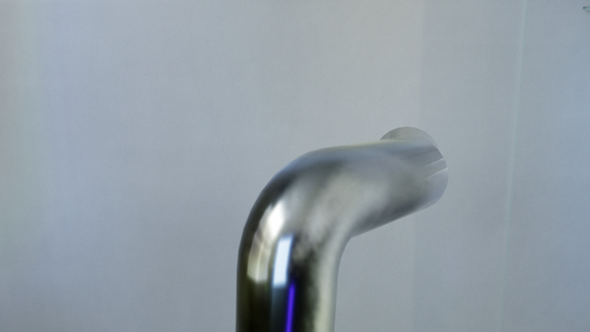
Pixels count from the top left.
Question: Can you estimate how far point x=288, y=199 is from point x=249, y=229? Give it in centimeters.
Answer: 0.9cm

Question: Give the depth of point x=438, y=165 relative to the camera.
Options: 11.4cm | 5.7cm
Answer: 11.4cm

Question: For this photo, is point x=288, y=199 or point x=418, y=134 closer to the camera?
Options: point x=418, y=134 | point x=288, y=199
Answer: point x=288, y=199

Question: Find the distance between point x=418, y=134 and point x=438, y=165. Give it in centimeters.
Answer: 1.4cm

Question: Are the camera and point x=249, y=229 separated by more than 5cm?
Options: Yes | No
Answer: Yes

